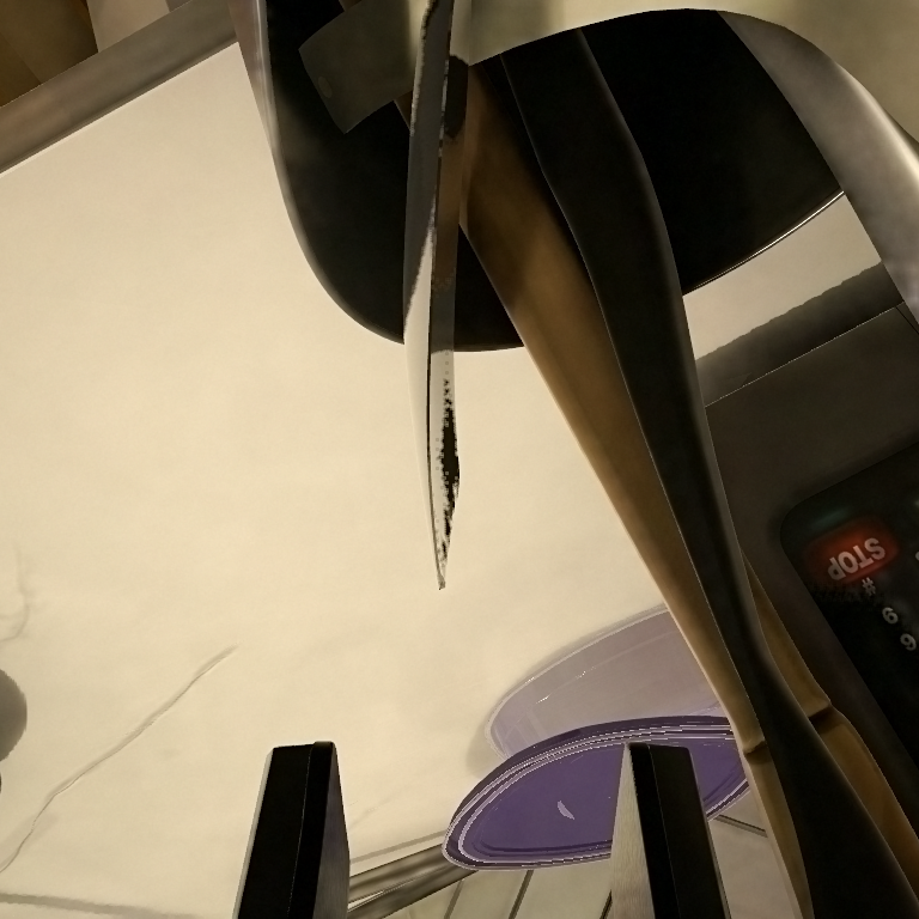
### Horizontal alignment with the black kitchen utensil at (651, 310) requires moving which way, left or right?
Right

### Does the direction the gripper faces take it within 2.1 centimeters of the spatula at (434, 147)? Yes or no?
No

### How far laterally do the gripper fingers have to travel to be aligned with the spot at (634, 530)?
2.9 centimeters to the right

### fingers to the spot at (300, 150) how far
14.1 centimeters

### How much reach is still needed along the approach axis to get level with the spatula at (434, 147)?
5.7 centimeters

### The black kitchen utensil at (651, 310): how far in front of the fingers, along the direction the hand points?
9.7 centimeters

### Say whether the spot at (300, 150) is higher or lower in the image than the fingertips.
Higher

